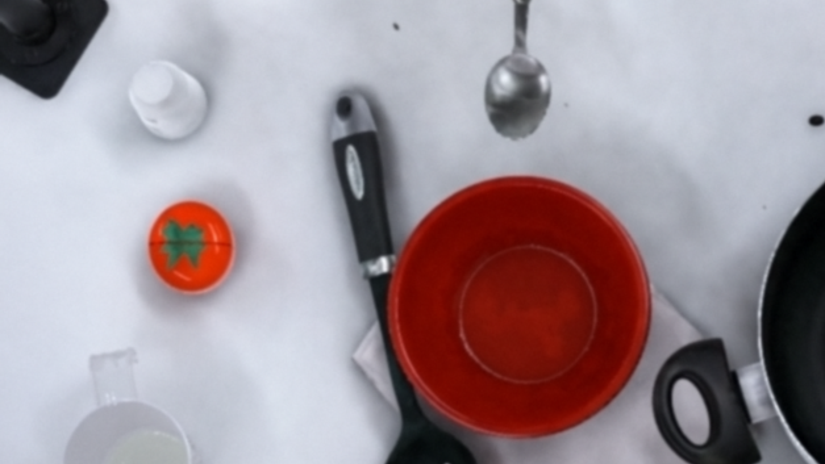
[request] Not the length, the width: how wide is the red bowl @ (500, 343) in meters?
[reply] 0.16
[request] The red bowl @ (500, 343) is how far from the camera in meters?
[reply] 2.37
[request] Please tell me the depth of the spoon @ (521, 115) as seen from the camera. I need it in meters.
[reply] 2.33
